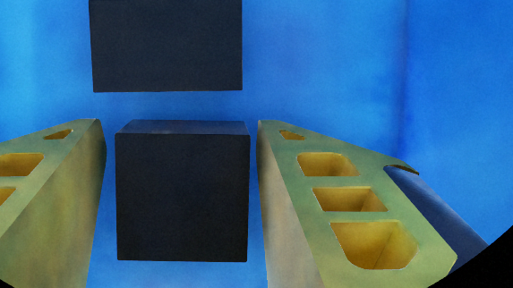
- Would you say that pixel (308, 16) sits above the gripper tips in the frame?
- Yes.
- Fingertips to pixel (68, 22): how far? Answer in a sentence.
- Pixel (68, 22) sits 4.5 centimetres from the gripper's fingertips.
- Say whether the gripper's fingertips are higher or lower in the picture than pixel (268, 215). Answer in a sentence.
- The gripper's fingertips are higher in the picture.
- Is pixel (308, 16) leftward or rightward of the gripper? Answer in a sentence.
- To grasp pixel (308, 16), the jaws have to slide right.
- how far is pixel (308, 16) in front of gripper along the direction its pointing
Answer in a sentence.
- Counting only the direction the gripper points, pixel (308, 16) is ahead of the jaw tips by 2.5 centimetres.
